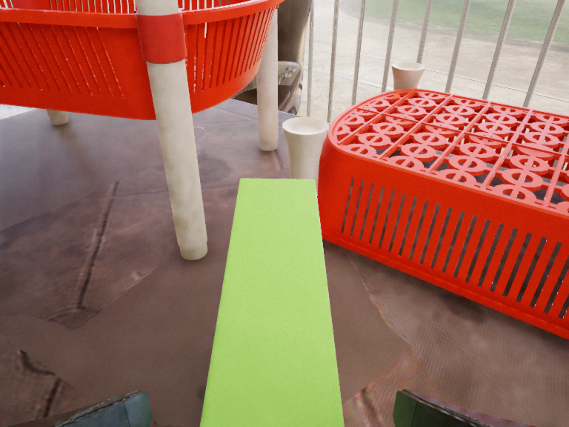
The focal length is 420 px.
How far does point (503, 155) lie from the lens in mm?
287

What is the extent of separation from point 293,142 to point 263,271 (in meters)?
0.144

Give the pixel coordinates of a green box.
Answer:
(269, 274)

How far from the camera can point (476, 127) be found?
0.336 m

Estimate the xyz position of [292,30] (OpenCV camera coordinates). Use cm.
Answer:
(2.1, -50.4, 116.3)

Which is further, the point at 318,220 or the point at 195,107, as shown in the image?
the point at 195,107

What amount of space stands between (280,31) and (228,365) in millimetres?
1229

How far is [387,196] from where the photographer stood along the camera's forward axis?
0.281 m

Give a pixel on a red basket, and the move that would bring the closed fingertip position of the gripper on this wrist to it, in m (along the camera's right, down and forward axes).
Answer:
(407, 118), offset (0.103, -0.128, 0.217)

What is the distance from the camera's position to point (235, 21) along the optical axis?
10.17 inches

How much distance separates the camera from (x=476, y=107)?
0.371 meters

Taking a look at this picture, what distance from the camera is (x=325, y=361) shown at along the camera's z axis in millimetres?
127

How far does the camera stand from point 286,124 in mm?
289

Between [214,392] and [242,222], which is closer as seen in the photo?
[214,392]

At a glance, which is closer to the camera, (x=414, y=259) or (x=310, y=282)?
(x=310, y=282)

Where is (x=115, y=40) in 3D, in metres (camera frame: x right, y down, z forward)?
(-0.092, -0.095, 0.232)

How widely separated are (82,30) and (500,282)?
281mm

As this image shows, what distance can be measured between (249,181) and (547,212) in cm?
16.3

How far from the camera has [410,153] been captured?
293 millimetres
